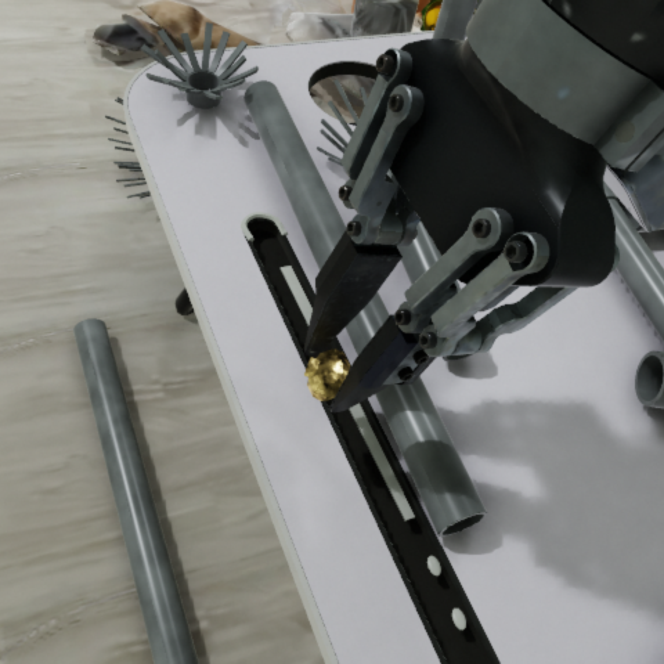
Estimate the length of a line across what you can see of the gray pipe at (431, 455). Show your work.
Real size ~ 2.1 cm
Opposite edges: (408, 466), (453, 445)
Apparent size = sqrt((453 - 408)**2 + (466 - 445)**2) = 50 px
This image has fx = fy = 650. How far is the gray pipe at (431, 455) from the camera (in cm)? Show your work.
Depth = focal length * real size / apparent size = 650 * 2.1 / 50 = 27.3 cm
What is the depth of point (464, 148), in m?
0.181
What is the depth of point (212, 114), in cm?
40.0
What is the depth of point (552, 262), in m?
0.158
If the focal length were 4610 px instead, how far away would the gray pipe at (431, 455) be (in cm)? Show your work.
Depth = focal length * real size / apparent size = 4610 * 2.1 / 50 = 193.6 cm
